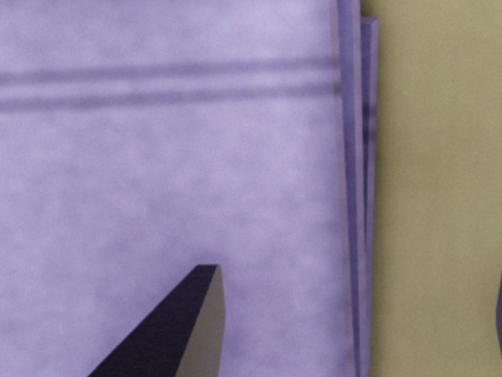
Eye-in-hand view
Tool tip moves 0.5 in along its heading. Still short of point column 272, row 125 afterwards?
Yes.
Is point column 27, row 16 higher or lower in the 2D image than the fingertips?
Point column 27, row 16 is higher in the 2D image.
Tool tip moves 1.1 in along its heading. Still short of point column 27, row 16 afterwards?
Yes.
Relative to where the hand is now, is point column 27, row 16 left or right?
From what I can see, left.
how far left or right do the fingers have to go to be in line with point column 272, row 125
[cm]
About 1.2 cm to the left.
